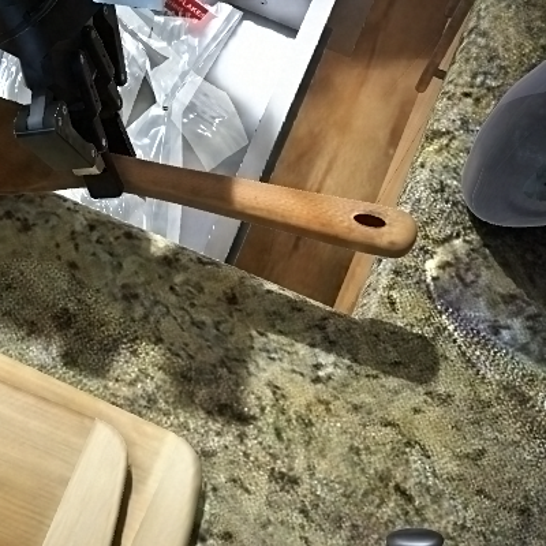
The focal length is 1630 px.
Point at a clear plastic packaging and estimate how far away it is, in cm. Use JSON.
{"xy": [163, 119], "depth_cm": 124.3}
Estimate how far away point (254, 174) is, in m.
1.193
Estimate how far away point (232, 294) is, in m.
1.080
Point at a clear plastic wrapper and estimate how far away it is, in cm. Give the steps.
Location: (201, 122)
Endpoints: (186, 137), (234, 106)
Size in the image = sqrt((234 - 186)^2 + (137 - 106)^2) = 57 px
Actual size ≈ 4.5 cm
Depth = focal length * actual size / size in the image = 1630 * 4.5 / 57 = 128.7 cm
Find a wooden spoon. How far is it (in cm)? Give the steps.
Location: (340, 225)
Endpoints: (257, 225), (266, 183)
Size in the image = sqrt((266 - 257)^2 + (225 - 183)^2) = 43 px
Actual size ≈ 2.7 cm
Depth = focal length * actual size / size in the image = 1630 * 2.7 / 43 = 102.3 cm
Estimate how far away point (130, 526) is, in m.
0.999
